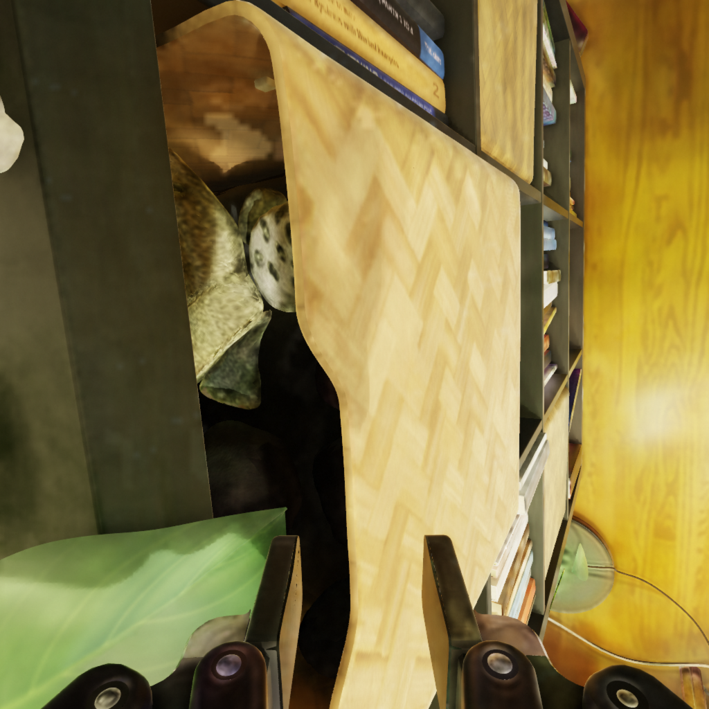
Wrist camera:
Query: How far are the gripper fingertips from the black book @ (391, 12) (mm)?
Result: My estimate: 346 millimetres.
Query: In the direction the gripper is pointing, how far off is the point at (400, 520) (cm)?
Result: The point at (400, 520): 6.9 centimetres.
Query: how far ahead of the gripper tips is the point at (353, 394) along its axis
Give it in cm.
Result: About 4.3 centimetres along the axis.
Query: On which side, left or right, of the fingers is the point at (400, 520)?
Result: Easy: right.
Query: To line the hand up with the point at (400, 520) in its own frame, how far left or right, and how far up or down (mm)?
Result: Shift 18 millimetres right and 28 millimetres down.
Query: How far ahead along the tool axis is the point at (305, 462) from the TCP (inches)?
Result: Close to 7.1 inches.
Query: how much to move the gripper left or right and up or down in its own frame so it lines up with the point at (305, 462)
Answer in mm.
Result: Move the gripper 34 millimetres left and 53 millimetres down.
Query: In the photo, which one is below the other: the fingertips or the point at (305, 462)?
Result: The fingertips appear below the point at (305, 462) in the photo.
